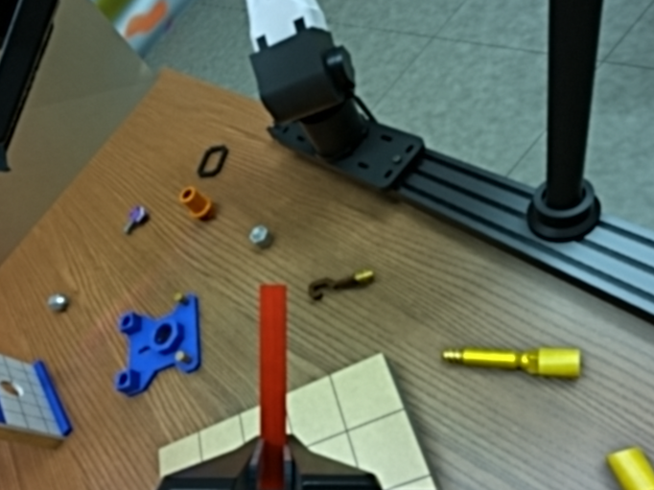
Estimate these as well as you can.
Prompt: From the wrist camera view, how far is the faceplate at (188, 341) from the fingertips?
Response: about 38.5 centimetres

